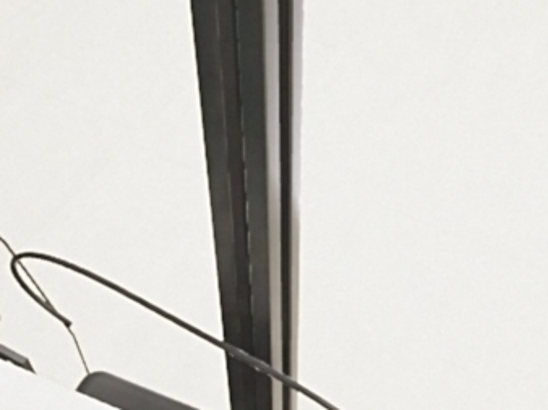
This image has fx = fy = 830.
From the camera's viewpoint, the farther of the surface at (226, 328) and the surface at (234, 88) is the surface at (226, 328).
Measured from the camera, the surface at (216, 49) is 0.193 meters away.
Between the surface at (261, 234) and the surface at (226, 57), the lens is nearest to the surface at (226, 57).
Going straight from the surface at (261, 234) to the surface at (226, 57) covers 0.055 meters.
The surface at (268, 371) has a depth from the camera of 0.264 meters.
